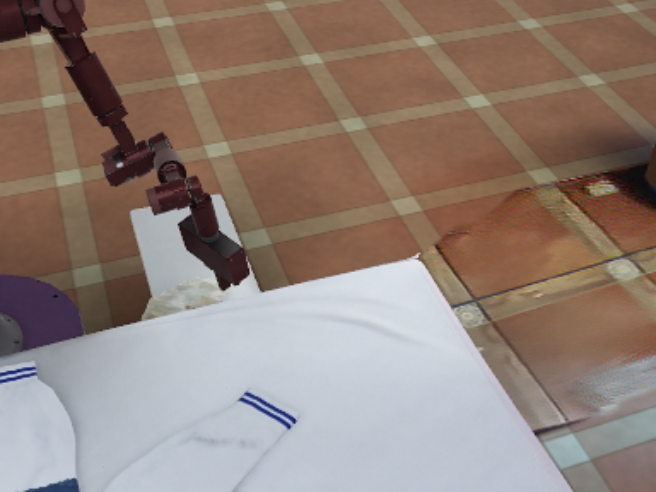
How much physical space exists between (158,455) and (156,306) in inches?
22.91

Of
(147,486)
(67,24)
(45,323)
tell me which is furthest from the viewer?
(45,323)

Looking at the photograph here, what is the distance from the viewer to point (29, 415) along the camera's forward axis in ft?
5.080

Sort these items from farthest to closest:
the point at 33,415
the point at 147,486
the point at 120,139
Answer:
1. the point at 120,139
2. the point at 33,415
3. the point at 147,486

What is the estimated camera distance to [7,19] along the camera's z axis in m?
1.748

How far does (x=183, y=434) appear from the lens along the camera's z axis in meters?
1.529

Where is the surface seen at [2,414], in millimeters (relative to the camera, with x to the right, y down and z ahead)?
(-569, 294, 1553)

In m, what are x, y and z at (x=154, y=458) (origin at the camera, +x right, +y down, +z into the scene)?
(-0.292, 0.358, 1.492)

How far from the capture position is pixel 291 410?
5.157ft

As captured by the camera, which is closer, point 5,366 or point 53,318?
point 5,366

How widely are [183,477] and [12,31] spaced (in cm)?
94.7

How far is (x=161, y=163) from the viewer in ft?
6.005

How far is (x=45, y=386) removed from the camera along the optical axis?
5.228 feet

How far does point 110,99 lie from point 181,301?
48.1 cm

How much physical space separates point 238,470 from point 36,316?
108.2 centimetres

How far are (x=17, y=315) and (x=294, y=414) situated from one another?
1.096m

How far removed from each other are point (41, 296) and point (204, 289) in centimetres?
56.8

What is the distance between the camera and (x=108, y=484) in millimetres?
1456

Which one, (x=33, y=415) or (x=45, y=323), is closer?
(x=33, y=415)

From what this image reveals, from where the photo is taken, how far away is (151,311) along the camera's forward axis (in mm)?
2039

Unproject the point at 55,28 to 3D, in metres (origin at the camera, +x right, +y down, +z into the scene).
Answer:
(-0.557, -0.445, 1.815)

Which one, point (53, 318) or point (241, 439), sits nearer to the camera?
point (241, 439)

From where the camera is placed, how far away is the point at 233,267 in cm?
179.3
